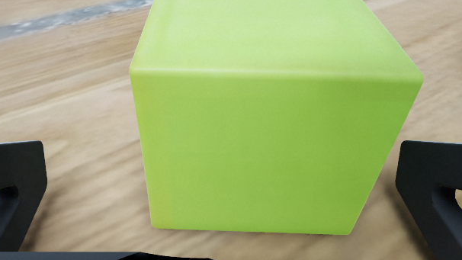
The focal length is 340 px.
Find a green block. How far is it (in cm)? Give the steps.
Position in the image: (237, 110)
Edges: (133, 99), (411, 106)
Span in the image = sqrt((411 - 133)^2 + (106 - 99)^2) = 278 px
Actual span ≈ 5.4 cm
Distance from the camera = focal length * actual span / span in the image = 340 * 5.4 / 278 = 6.6 cm
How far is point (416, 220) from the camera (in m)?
0.088
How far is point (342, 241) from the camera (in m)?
0.092
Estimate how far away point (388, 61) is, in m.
0.065
